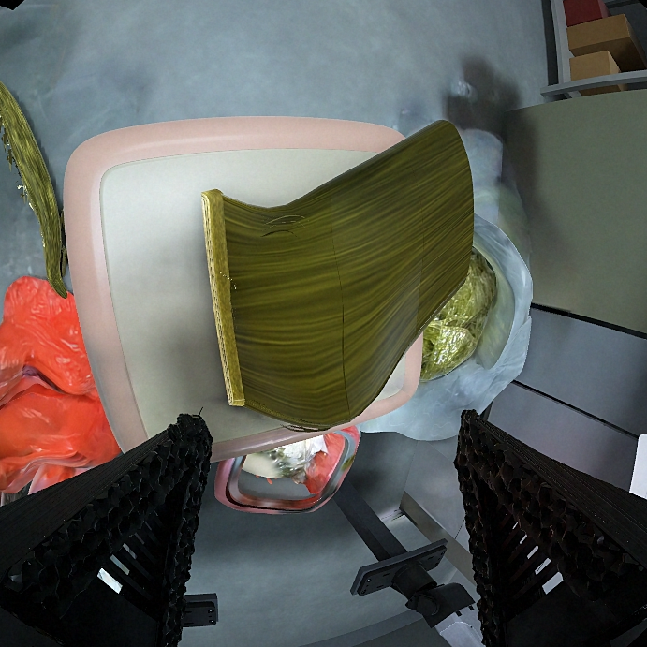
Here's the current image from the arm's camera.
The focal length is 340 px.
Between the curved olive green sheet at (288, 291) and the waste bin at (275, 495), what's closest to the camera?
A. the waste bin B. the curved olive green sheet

B.

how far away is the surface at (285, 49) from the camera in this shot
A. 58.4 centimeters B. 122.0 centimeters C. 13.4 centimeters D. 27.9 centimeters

A.

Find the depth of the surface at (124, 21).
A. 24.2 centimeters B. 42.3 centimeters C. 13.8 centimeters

B.

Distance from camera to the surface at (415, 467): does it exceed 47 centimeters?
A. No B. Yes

B.

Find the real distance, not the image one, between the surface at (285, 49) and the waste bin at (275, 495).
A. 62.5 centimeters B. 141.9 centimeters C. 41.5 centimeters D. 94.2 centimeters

D.

